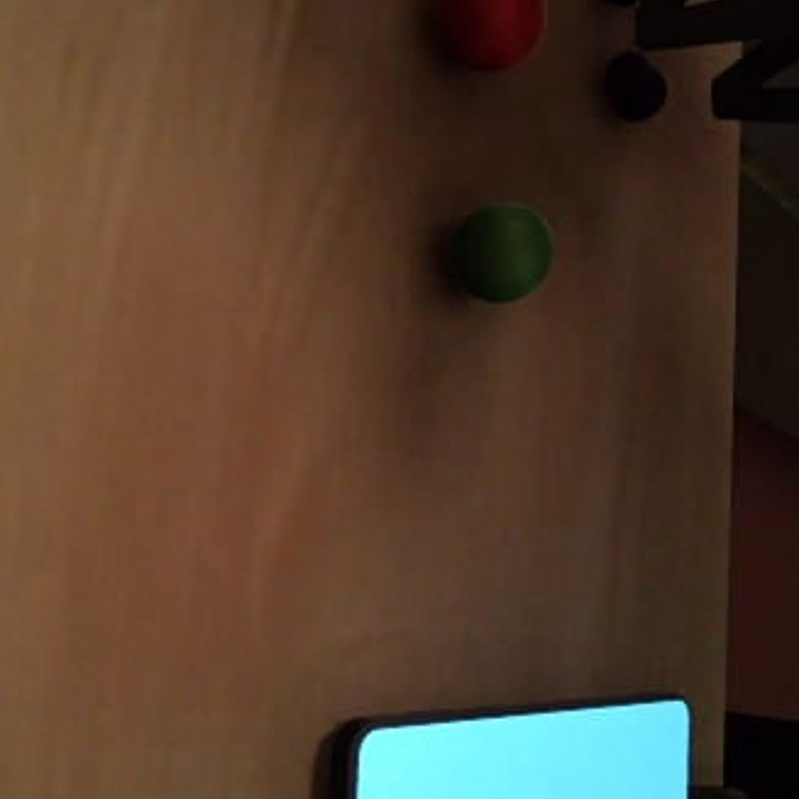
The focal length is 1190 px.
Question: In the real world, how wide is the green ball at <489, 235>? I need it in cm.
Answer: 2.9 cm

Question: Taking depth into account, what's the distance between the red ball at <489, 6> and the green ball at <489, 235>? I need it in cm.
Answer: 6.1 cm

